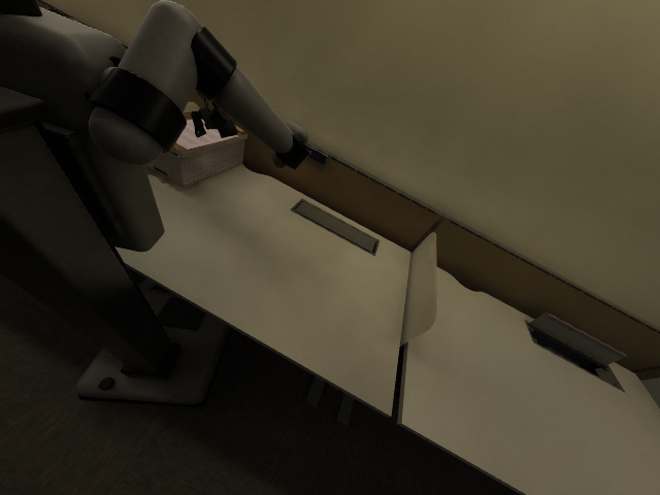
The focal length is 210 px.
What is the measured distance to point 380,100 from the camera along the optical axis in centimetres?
88.7

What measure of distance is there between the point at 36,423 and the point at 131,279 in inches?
37.18

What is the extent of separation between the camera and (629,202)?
79.4 centimetres

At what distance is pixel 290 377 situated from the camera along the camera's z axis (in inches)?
48.27

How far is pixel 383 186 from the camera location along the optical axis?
3.432ft

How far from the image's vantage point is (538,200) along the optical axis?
0.893 metres

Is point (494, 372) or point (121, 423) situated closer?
point (494, 372)

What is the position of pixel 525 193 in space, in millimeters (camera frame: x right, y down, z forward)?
(844, -234, 895)

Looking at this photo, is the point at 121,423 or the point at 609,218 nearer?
the point at 609,218

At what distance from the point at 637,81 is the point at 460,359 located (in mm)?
1053

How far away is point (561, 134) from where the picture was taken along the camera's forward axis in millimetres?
753

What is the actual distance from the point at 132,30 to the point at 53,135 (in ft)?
4.639

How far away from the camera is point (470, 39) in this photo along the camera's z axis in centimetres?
69.9

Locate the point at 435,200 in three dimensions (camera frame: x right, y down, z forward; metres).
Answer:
(0.534, -0.237, 1.046)

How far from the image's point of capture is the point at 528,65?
687 mm

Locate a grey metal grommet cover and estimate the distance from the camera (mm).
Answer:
[314,215], 1110 mm

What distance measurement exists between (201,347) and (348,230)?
934 mm

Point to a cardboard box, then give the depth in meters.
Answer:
[210,162], 0.975 meters
